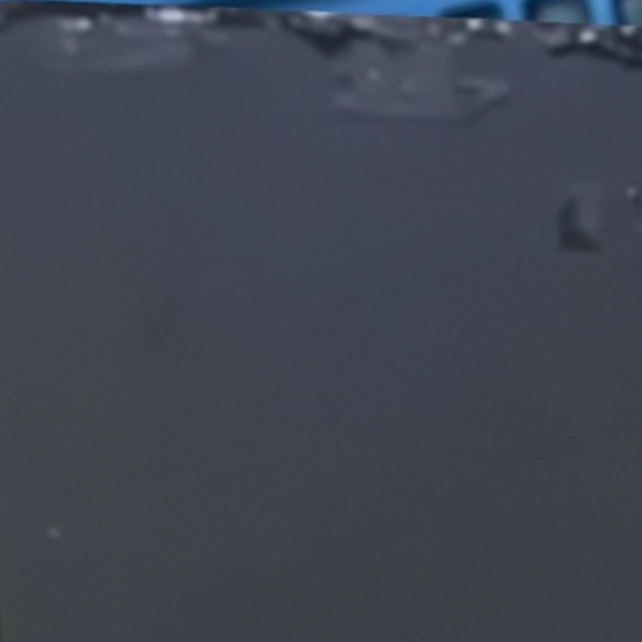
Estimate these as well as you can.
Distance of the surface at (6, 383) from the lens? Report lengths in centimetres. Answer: about 10.1 cm
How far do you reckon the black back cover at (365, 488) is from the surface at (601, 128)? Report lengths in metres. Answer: about 0.035 m
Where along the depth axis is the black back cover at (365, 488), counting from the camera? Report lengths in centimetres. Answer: about 10.0 cm
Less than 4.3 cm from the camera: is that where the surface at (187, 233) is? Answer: no
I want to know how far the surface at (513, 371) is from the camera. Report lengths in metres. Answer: about 0.097 m
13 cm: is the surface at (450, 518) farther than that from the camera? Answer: no
